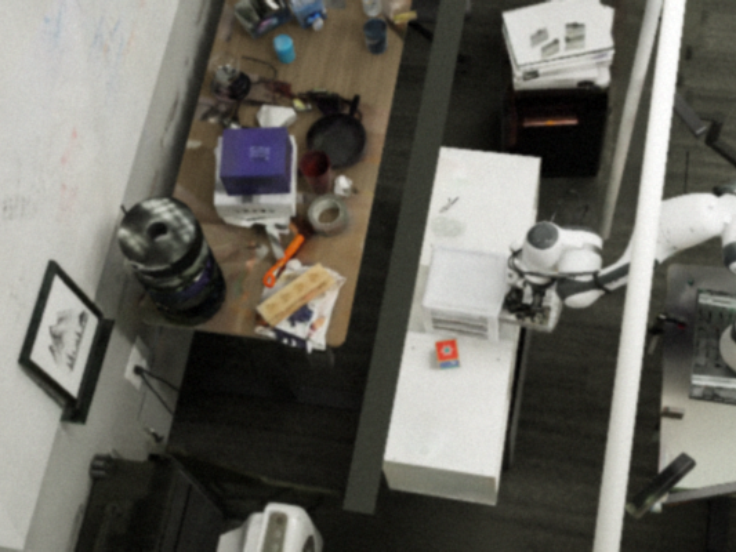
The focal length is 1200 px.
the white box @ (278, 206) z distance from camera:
327 cm.
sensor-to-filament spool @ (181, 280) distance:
305 cm.
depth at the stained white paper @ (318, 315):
327 cm.
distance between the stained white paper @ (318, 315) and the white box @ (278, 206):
32 cm.
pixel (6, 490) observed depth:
276 cm.
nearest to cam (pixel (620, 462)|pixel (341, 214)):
Pixel (620, 462).
